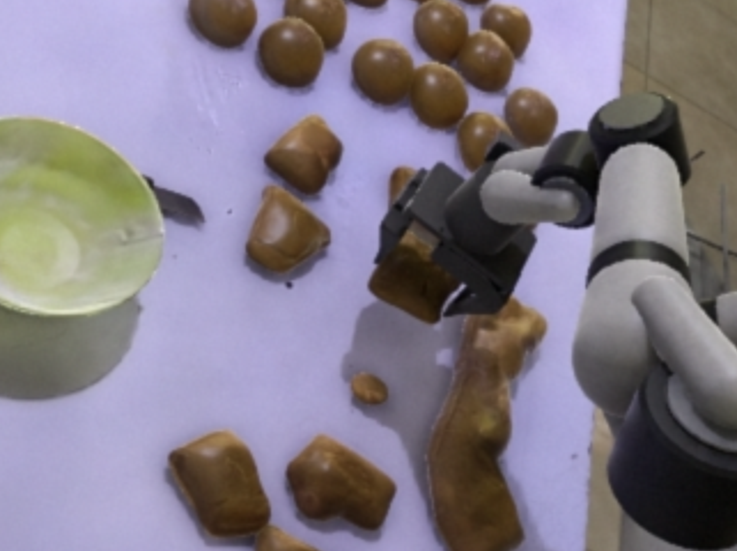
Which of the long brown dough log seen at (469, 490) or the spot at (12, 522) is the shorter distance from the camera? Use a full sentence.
Depth-wise, of the long brown dough log seen at (469, 490) and the spot at (12, 522), the nearer is the spot at (12, 522).
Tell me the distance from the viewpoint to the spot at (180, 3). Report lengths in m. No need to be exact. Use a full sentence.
In camera coordinates, the spot at (180, 3) has a depth of 1.14 m.
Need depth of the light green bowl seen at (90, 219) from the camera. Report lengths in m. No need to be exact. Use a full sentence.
The light green bowl seen at (90, 219) is at a depth of 0.97 m.
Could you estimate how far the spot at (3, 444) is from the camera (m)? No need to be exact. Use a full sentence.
From where the picture was taken, the spot at (3, 444) is about 0.87 m away.
